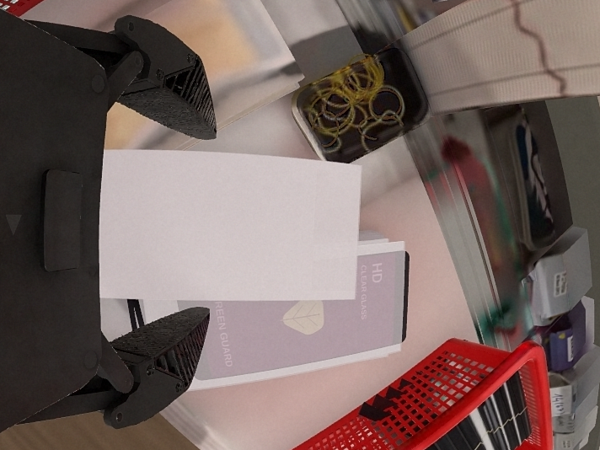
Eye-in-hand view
The black tray at (399, 64) lies at roughly 231 mm from the camera.
The point at (572, 279) lies at roughly 310 mm from the camera.
The point at (530, 388) lies at roughly 247 mm from the camera.
The distance from the camera to the point at (533, 379) is 238 mm.
Given the point at (533, 115) and the point at (407, 445), the farther one from the lens is the point at (533, 115).
